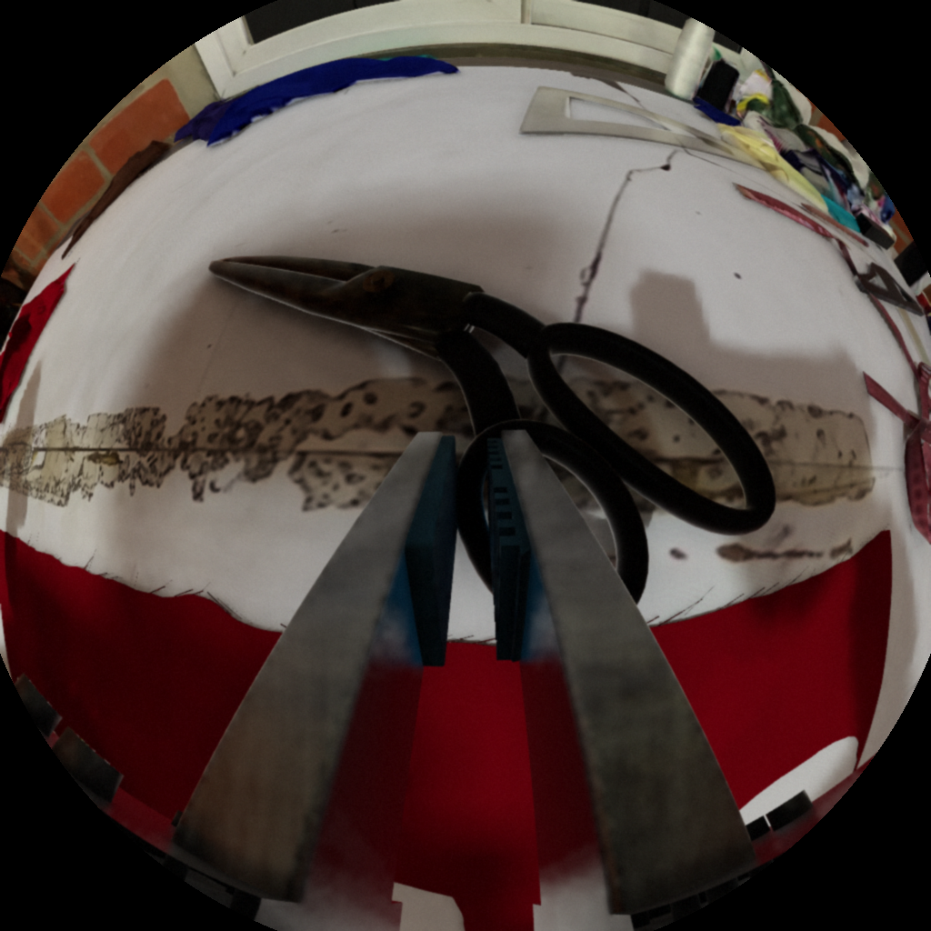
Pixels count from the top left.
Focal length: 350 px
In the gripper's frame, what is the left/right and up/down move toward the set square seen at (551, 113) in cm? Answer: right by 6.3 cm / up by 24.2 cm
Tell me whether the jaws would still fall short of the set square seen at (551, 113) once pushed 8 cm along their axis. (yes/no) Answer: yes
